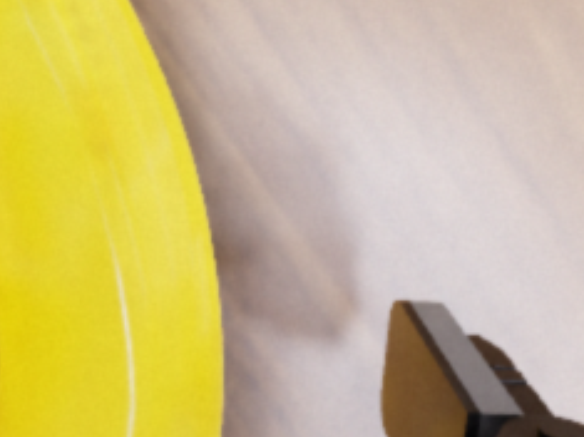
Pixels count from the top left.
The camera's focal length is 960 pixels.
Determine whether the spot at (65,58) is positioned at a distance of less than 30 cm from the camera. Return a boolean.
True
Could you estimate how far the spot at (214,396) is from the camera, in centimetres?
14.9 cm.
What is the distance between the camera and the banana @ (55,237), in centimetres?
13.4 cm.
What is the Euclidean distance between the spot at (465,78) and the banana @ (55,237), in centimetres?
8.1 cm.
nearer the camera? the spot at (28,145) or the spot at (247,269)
The spot at (28,145).
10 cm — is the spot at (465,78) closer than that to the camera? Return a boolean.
False
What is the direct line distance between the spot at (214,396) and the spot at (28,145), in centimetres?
4.8 cm.
